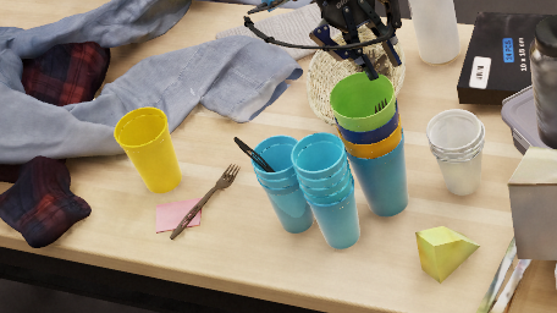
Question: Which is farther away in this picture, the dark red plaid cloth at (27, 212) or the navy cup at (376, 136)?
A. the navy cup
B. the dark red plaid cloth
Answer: B

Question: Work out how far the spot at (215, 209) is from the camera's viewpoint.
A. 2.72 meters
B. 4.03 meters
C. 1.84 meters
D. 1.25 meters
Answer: C

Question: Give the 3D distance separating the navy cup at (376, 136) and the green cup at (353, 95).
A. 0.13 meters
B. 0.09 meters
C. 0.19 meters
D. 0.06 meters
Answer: B

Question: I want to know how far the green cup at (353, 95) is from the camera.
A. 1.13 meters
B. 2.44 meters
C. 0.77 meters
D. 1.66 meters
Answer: D

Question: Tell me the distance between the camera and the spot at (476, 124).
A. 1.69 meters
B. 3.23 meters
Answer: A

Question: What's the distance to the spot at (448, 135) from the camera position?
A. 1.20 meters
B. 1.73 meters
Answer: B

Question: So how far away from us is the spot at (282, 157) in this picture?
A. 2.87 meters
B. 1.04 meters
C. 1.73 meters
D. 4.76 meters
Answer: C

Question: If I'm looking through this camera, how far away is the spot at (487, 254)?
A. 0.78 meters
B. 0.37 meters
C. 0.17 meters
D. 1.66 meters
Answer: D

